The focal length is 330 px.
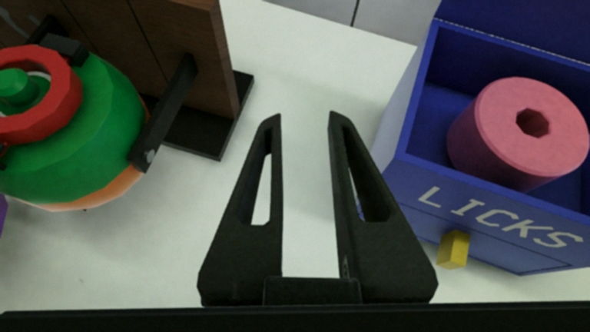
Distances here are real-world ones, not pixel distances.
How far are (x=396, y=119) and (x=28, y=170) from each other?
0.791 ft

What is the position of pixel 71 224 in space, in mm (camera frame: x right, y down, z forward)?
(-208, 54, 310)

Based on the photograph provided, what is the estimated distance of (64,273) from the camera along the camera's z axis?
0.29 metres

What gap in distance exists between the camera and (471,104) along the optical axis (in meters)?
0.24

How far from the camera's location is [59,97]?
0.20 m

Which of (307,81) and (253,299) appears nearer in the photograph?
(253,299)

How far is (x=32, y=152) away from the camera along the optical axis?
200 millimetres

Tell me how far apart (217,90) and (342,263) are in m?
0.25

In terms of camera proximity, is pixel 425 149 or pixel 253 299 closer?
pixel 253 299

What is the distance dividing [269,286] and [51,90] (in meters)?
0.21

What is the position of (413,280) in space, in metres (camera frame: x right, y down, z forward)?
(0.024, 0.024, 0.069)

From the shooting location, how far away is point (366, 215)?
0.10 m

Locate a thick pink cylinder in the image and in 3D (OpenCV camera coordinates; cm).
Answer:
(529, 154), at (14.9, -0.8, 21.3)

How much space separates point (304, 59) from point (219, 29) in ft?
0.56

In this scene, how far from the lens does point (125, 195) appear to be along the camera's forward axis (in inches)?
12.72

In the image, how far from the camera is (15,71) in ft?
0.64

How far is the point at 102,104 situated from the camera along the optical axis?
215mm

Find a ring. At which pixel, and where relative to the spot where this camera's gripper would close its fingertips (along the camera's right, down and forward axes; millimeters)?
(54, 116), offset (-144, -14, 69)

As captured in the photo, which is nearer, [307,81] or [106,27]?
[106,27]
